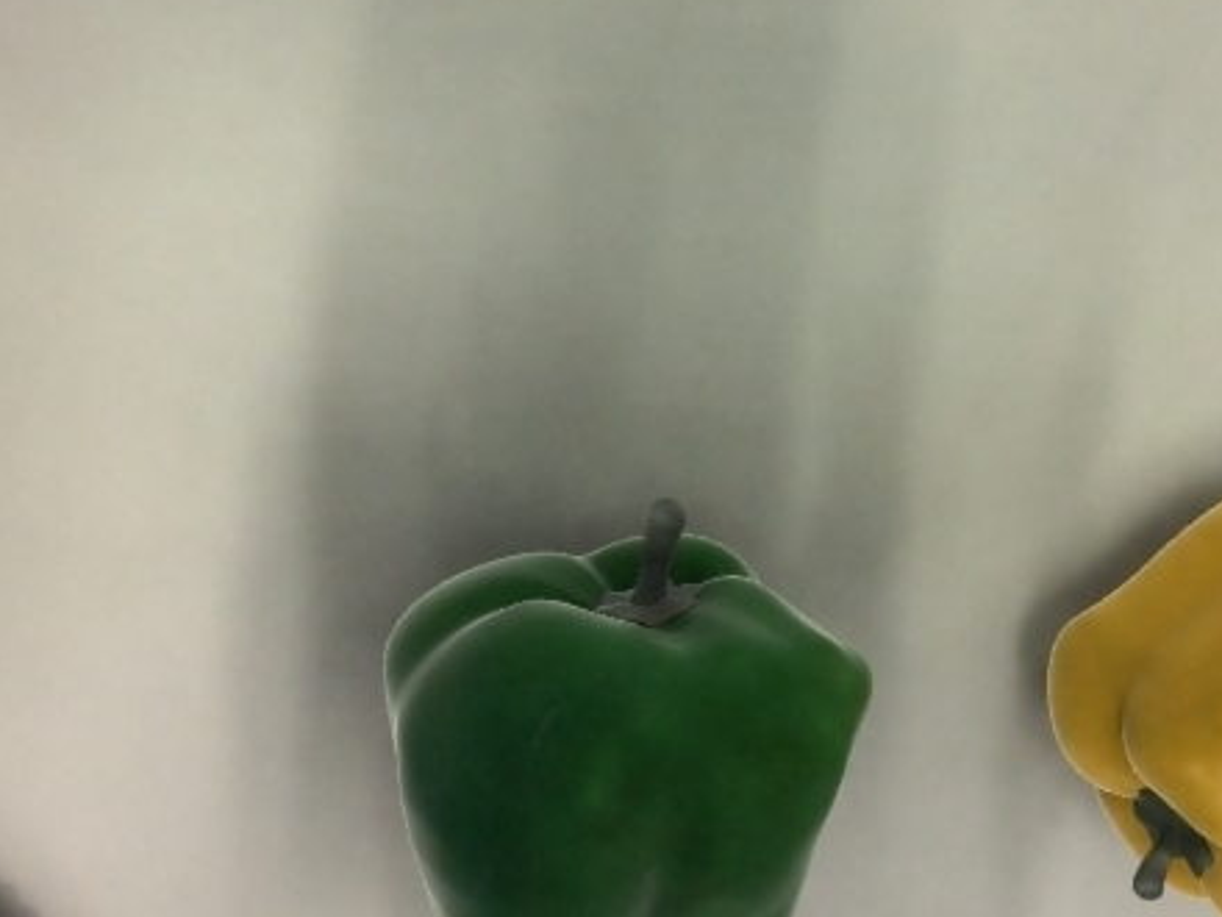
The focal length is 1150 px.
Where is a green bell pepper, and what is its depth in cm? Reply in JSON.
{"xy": [559, 732], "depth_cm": 16.3}
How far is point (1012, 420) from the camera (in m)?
0.265
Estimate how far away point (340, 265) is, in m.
0.230
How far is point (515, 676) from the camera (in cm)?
16.7
